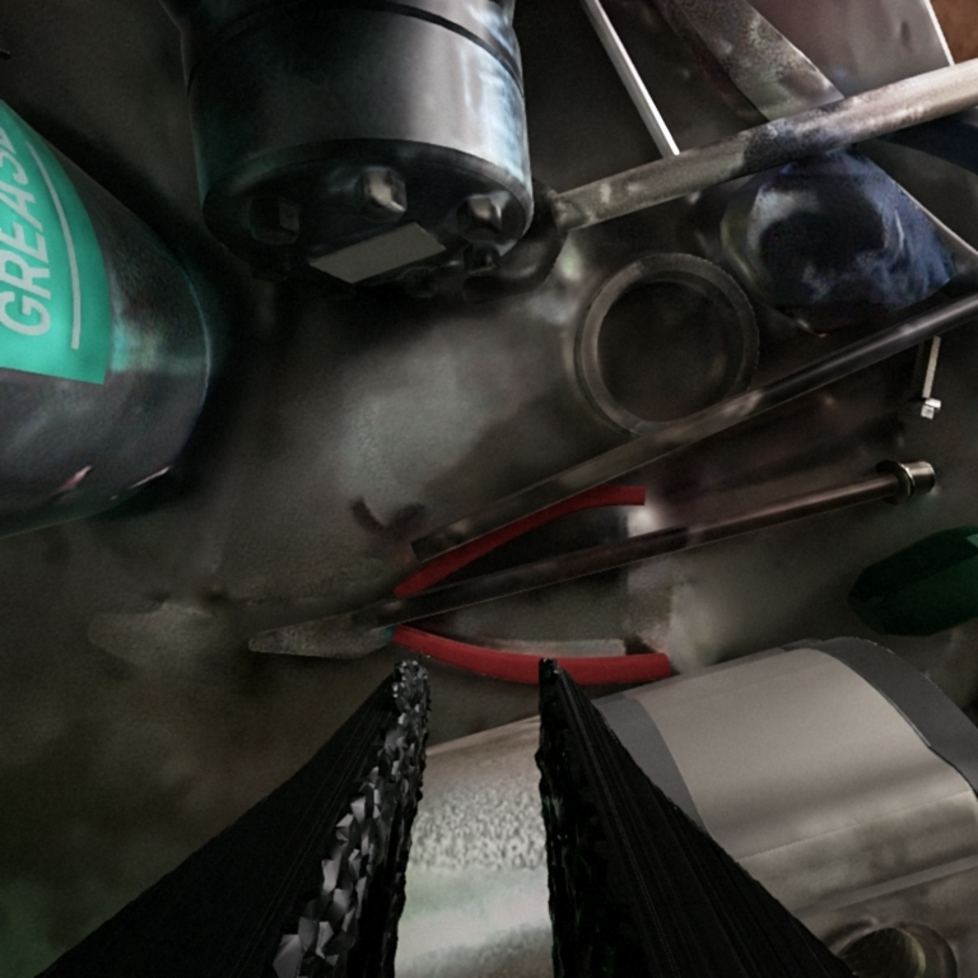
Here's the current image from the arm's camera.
Find: distance between gripper tips and the blue rag. [mm] 171 mm
How much should the hand move in the plane at right angles to the fingers to point right at the combination spanner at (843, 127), in mm? right 107 mm, then up 107 mm
What's the offset between my fingertips and the hex flange bolt at (925, 371), per axis of my own frame, in mm? right 150 mm, then up 34 mm, then forward 115 mm
What advance is still needed to bring the fingertips level with the red handled pliers at (348, 641), in mm? 71 mm
